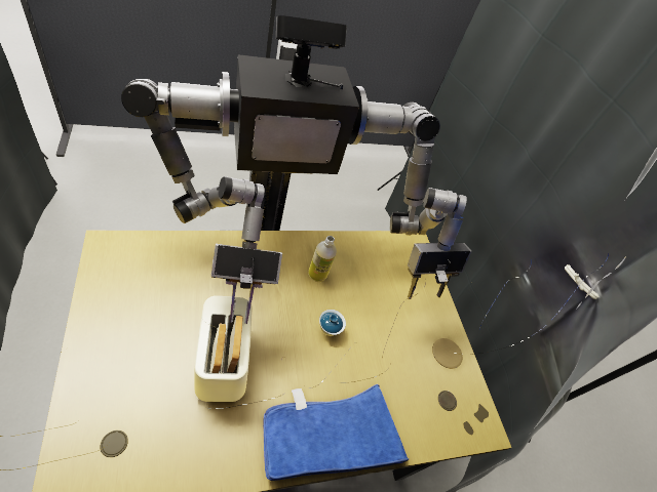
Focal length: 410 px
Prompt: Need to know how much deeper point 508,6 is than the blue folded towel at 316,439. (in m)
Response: I'd say 0.56 m.

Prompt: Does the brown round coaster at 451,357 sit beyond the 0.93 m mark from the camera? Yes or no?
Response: Yes.

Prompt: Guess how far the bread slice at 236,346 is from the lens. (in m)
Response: Its depth is about 0.98 m.

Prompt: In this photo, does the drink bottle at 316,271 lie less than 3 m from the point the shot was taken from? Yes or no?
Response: Yes.

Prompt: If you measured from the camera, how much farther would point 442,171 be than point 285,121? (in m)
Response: By about 1.13 m.

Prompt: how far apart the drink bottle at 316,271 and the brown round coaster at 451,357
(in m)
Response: About 0.51 m.

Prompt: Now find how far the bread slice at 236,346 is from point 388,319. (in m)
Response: Roughly 0.56 m in a straight line.

